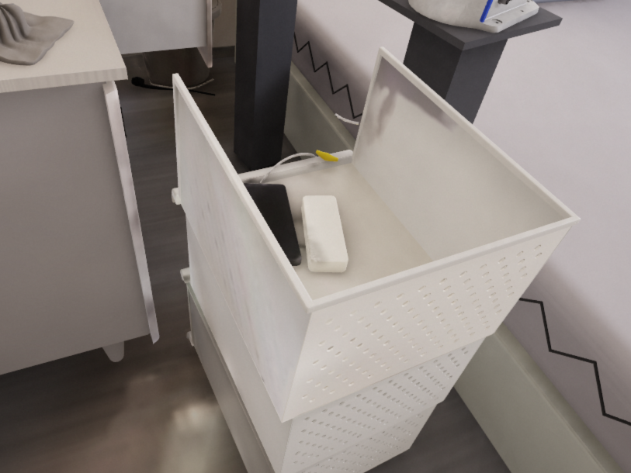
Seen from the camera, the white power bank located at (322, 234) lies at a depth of 0.76 meters.
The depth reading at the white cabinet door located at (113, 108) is 0.65 meters.
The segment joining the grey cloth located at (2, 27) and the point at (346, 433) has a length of 0.70 meters.
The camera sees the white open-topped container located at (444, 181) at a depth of 0.73 meters.
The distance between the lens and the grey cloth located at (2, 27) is 0.61 meters.
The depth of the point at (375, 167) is 0.87 meters.
